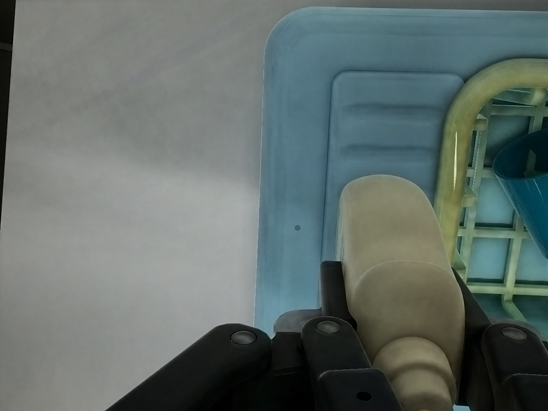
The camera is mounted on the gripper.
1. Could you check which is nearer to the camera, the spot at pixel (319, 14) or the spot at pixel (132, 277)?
The spot at pixel (319, 14)
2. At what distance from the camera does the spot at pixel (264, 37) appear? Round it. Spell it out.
Thirty-one centimetres
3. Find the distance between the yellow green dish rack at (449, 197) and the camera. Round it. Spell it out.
Twenty-two centimetres
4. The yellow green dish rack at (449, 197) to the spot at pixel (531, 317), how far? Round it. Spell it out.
Thirteen centimetres
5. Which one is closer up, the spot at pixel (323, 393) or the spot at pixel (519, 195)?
The spot at pixel (323, 393)
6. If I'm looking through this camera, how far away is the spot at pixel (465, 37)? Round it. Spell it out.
Twenty-two centimetres
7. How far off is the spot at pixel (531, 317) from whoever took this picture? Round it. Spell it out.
Thirty-one centimetres
